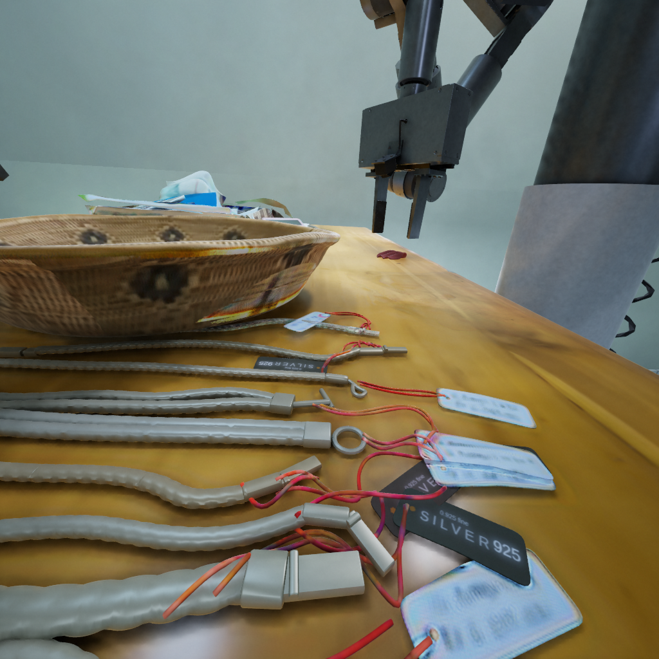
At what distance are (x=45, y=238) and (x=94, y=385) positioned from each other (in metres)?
0.237

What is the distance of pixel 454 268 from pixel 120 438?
1.426 metres

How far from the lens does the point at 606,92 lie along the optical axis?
306 mm

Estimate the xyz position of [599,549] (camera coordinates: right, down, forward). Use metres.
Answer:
(0.072, 0.059, 0.078)

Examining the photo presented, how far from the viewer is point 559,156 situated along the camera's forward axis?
352 mm

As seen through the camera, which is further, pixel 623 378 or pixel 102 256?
pixel 623 378

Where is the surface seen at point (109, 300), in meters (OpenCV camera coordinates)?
(-0.104, -0.014, 0.138)

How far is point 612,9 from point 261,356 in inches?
19.13

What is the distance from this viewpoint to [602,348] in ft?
0.653

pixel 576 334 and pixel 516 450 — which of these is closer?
pixel 516 450

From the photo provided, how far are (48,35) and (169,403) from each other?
156.8 cm

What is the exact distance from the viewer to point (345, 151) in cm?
113.0

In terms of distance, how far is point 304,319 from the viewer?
20.7 cm

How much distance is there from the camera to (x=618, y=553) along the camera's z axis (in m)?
0.077

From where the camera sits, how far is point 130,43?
979 mm

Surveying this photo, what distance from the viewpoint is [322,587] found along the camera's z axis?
0.204ft

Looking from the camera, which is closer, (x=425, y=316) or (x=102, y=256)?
(x=102, y=256)

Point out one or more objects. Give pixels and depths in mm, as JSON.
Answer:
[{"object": "tagged bracelet", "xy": [331, 513], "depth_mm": 77}, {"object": "woven brown basket", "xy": [200, 281], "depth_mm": 151}]
